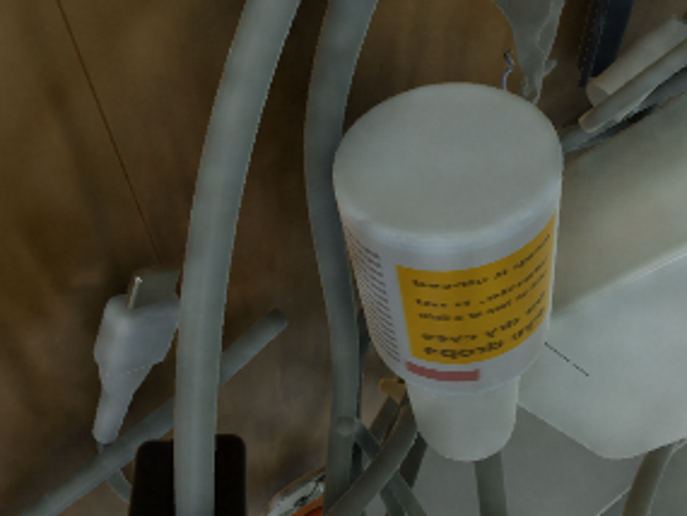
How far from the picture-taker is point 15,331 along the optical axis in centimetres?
9.3

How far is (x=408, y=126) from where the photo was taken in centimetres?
9.4

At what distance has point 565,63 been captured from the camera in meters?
0.141

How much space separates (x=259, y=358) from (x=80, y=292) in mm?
56

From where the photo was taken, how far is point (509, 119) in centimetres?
9.2

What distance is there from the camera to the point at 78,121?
7.6 cm

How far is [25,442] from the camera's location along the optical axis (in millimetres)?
113

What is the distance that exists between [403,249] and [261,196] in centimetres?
2.9

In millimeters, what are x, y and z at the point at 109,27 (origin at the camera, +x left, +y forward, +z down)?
(22, 70, -21)

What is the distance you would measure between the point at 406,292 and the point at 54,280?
0.042 m

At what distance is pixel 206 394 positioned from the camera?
8.1 centimetres

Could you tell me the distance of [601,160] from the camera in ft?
0.481

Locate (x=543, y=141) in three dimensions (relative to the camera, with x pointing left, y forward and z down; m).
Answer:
(-0.021, 0.089, -0.013)
